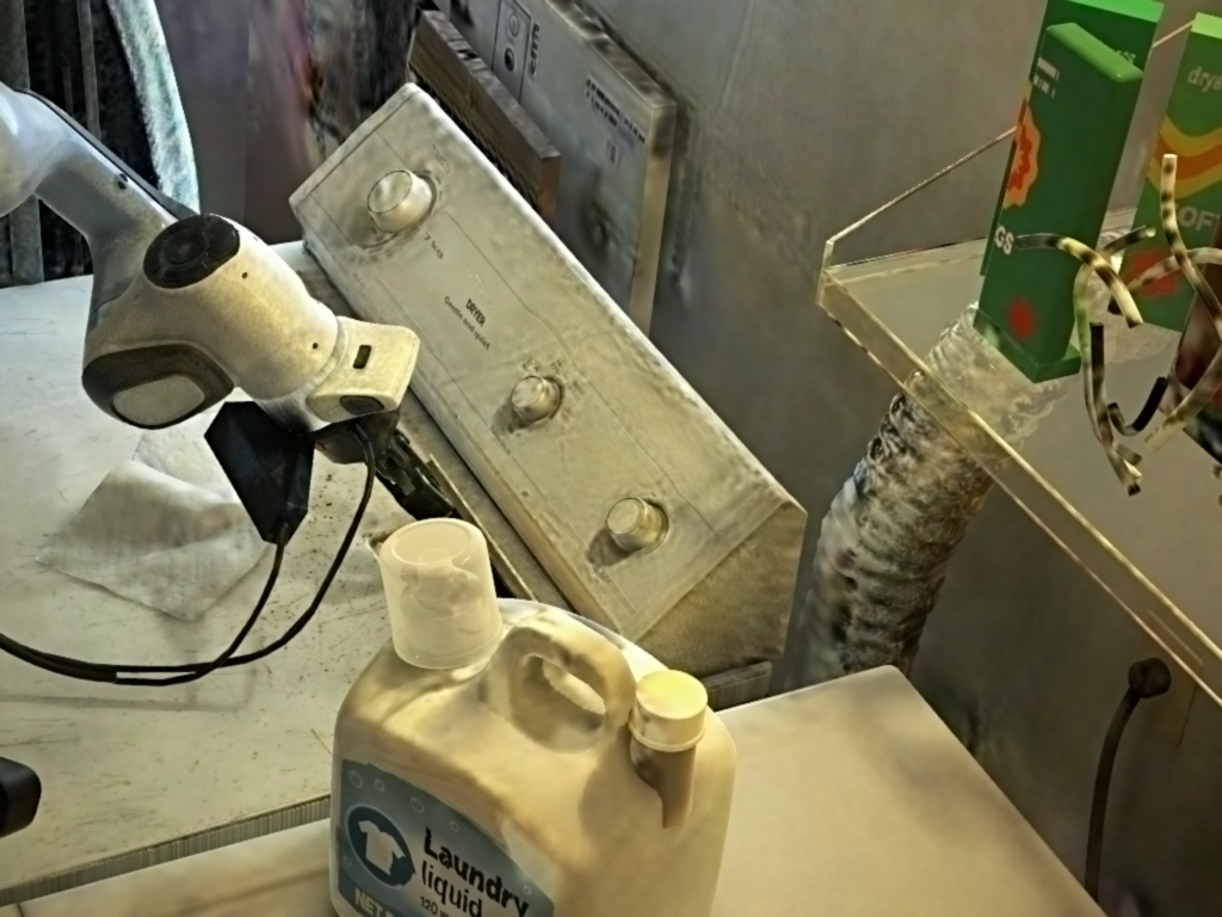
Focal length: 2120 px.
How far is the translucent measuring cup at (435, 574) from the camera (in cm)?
123.5
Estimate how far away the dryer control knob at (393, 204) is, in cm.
201.4
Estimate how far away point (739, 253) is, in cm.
217.5
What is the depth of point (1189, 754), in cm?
169.5
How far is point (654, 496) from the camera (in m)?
1.661
